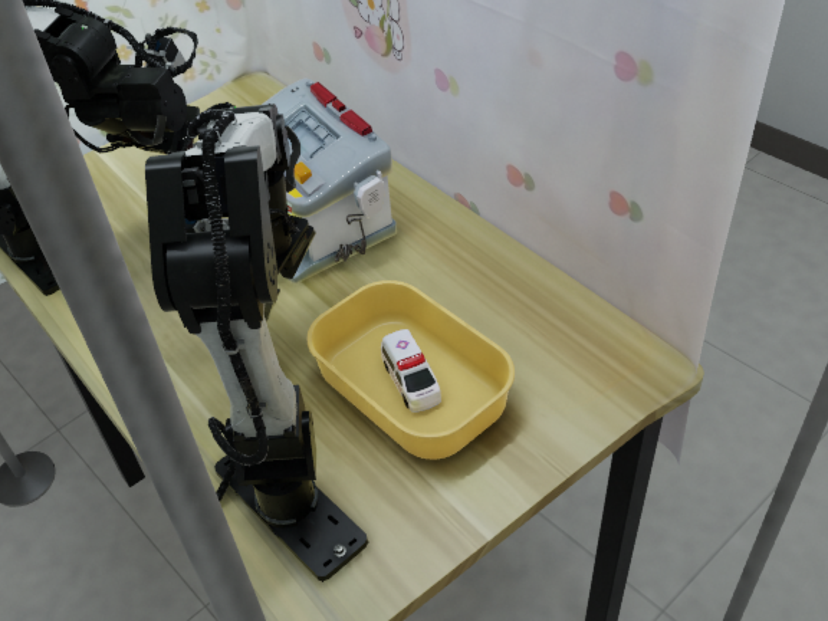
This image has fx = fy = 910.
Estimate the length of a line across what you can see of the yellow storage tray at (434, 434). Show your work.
Real size ≈ 16.5 cm
Edges: (366, 415), (454, 314)
Apparent size = sqrt((454 - 366)^2 + (415 - 314)^2) = 134 px
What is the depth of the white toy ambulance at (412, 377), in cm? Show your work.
Real size ≈ 10.3 cm
Edges: (390, 333), (428, 408)
Apparent size = sqrt((428 - 390)^2 + (408 - 333)^2) = 84 px
Depth = focal length * real size / apparent size = 910 * 10.3 / 84 = 111.6 cm
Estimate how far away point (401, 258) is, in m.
1.28
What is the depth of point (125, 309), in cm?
32.1
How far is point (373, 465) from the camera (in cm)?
104.2
